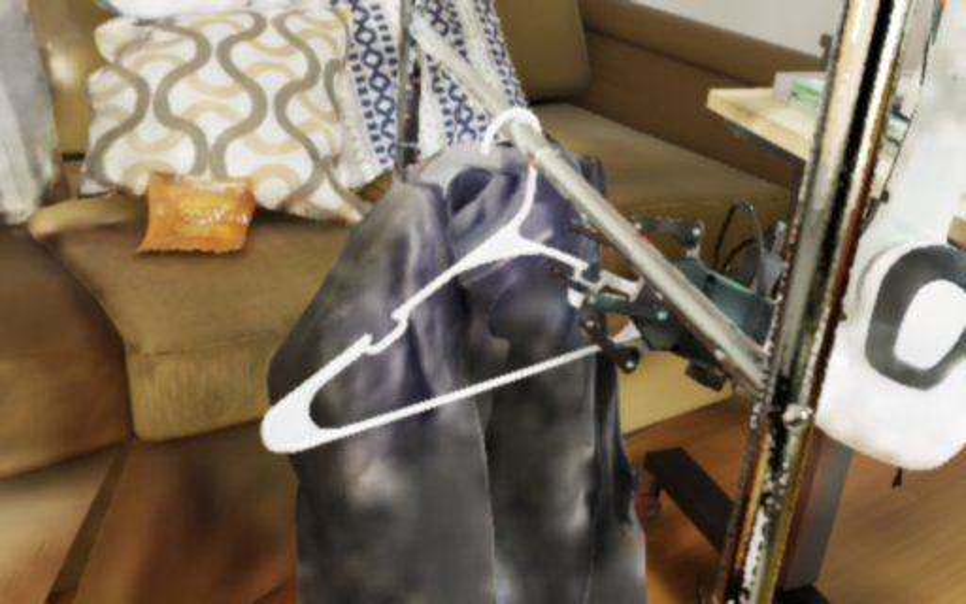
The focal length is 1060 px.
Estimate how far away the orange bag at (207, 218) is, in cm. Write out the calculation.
Actual size ≈ 13.9 cm
Edges: (149, 218), (250, 218)
Size in pixels = 250 − 149 = 101 px
Distance = focal length × actual size ÷ size in pixels = 1060 × 13.9 ÷ 101 = 145.9 cm
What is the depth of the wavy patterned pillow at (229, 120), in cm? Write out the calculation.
Actual size ≈ 37.1 cm
Edges: (89, 128), (341, 114)
Size in pixels = √((341 − 89)² + (128 − 114)²) = 252 px
Distance = focal length × actual size ÷ size in pixels = 1060 × 37.1 ÷ 252 = 156.1 cm
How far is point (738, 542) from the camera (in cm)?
49.1
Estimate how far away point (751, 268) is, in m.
0.93
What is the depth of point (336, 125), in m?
1.65
